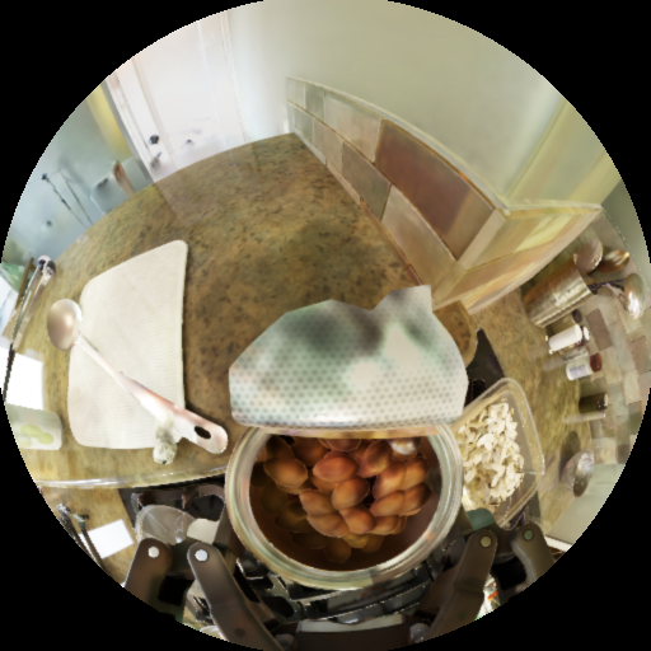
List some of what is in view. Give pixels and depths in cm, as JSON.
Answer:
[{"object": "white salt shaker", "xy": [575, 333], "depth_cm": 27.9}, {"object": "nuts", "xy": [378, 524], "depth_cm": 6.3}, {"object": "serving spoon", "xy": [181, 416], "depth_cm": 14.4}, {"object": "metal utensil holder", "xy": [556, 290], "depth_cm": 29.2}]

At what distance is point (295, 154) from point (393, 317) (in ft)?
1.101

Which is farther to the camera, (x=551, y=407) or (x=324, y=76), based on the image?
(x=551, y=407)

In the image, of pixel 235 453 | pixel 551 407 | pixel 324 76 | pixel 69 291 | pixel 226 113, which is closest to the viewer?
pixel 235 453

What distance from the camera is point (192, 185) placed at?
25.8cm

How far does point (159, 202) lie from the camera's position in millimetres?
248

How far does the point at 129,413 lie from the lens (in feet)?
0.459

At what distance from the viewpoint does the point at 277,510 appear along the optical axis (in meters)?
0.072

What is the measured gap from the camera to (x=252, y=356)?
65 millimetres

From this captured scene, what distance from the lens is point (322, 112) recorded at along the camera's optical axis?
0.195 metres

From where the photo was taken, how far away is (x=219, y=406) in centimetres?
15.7

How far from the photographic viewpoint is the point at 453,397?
6.6 centimetres

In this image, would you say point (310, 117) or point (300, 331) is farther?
point (310, 117)

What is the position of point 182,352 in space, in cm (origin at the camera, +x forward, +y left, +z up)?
(17.1, 12.5, -2.4)

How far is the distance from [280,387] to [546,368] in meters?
0.593

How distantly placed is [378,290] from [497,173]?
0.134m

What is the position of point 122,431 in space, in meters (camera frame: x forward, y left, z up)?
(0.133, 0.185, -0.097)

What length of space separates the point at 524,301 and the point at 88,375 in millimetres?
781
